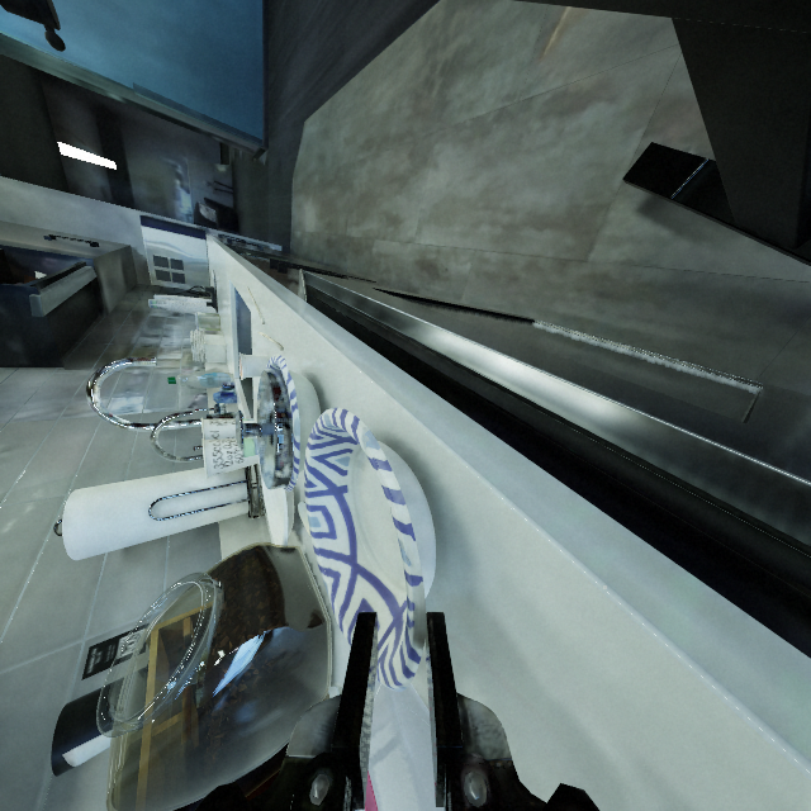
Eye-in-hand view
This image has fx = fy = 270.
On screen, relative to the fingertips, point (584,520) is higher.
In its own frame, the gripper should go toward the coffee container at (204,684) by 0.179 m to the left and 0.186 m down.
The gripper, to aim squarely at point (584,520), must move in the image up.
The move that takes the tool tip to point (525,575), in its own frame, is 0.049 m to the right, 0.020 m up and 0.005 m forward.
